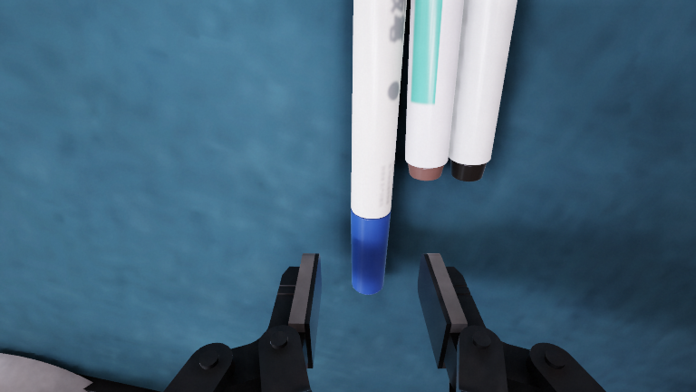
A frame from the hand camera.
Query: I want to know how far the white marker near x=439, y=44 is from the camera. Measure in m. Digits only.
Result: 0.109
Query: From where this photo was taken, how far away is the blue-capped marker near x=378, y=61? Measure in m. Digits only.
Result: 0.111
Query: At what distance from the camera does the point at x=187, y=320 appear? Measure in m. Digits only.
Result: 0.193
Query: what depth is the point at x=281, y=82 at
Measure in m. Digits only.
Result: 0.131
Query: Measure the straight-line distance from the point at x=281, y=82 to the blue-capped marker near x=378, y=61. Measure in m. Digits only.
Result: 0.040
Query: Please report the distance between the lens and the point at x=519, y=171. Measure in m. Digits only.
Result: 0.149
